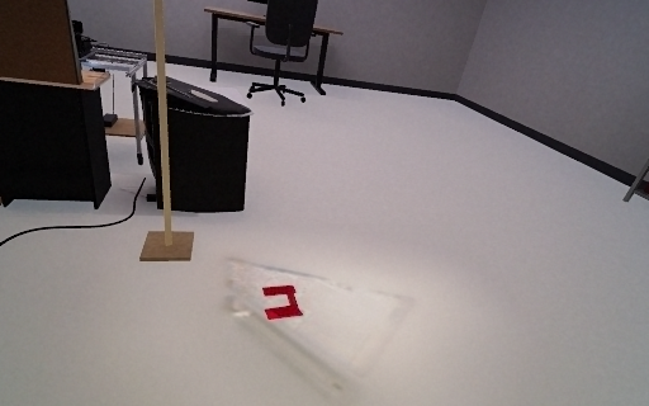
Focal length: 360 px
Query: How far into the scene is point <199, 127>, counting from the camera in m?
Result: 1.54 m.
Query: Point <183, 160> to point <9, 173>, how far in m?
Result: 0.66 m.
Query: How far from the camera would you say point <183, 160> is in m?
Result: 1.59 m.
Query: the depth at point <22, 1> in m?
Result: 1.20 m.
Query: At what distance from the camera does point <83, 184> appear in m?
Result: 1.54 m.
